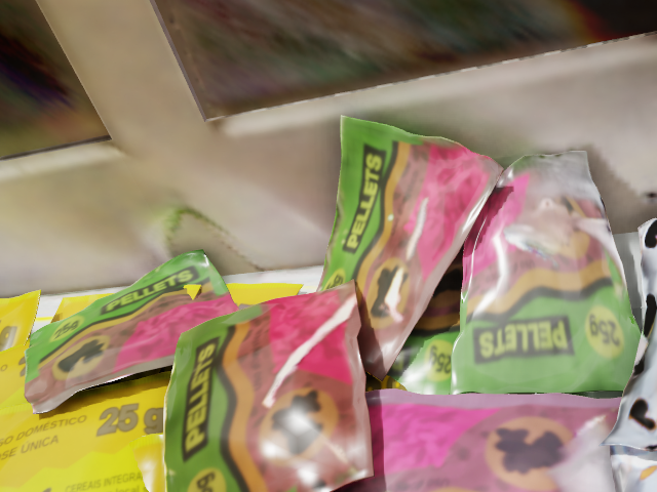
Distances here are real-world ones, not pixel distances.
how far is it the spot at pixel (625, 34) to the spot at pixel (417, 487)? Roughly 6.0 inches.
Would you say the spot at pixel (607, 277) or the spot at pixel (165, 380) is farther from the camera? The spot at pixel (165, 380) is further.
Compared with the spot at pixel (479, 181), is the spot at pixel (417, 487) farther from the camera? No
